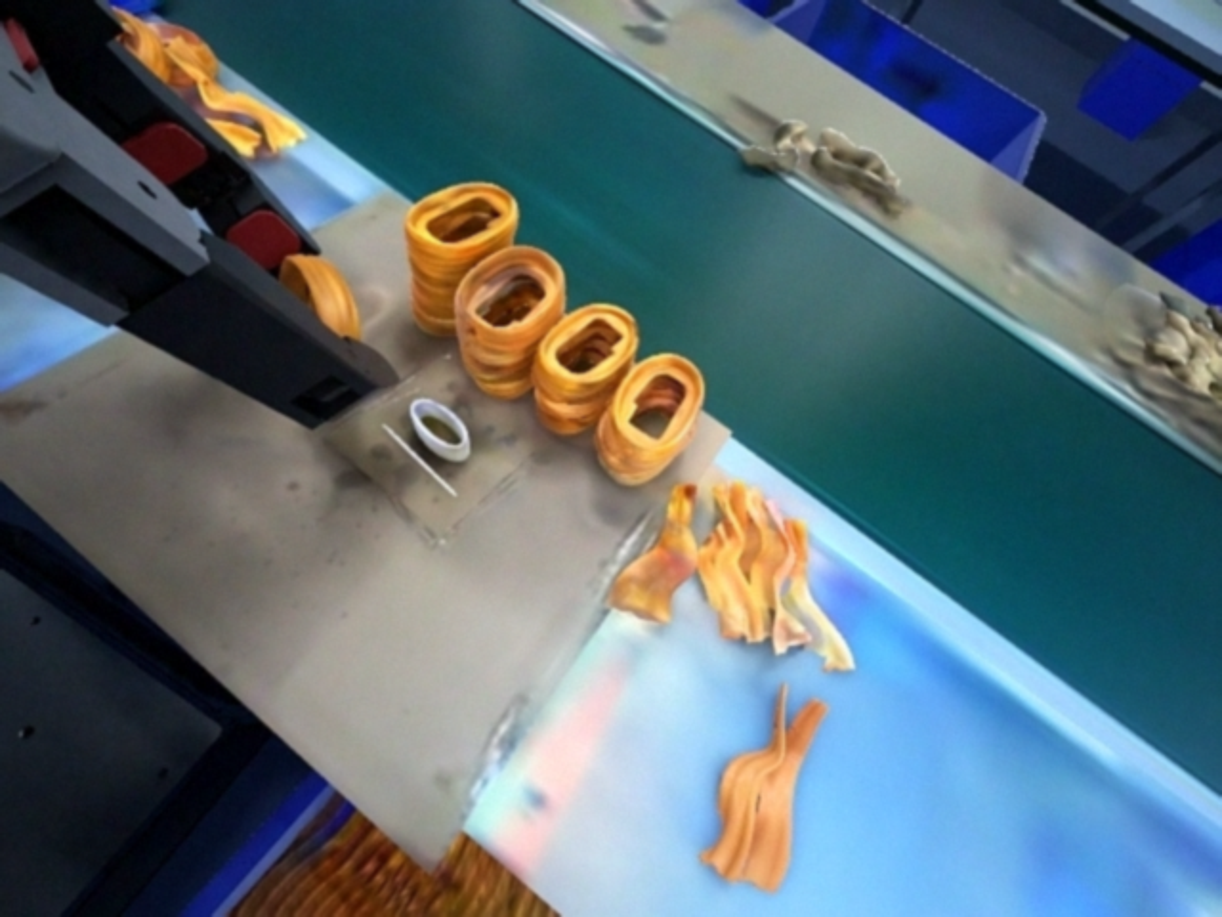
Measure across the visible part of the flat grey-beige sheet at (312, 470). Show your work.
Physical span ≈ 42.0 cm
Endpoints: (112, 334), (582, 654)
Span in the image = √((582 - 112)² + (654 - 334)²) = 569 px
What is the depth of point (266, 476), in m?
0.325
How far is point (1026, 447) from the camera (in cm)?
51.5
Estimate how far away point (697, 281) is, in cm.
50.8
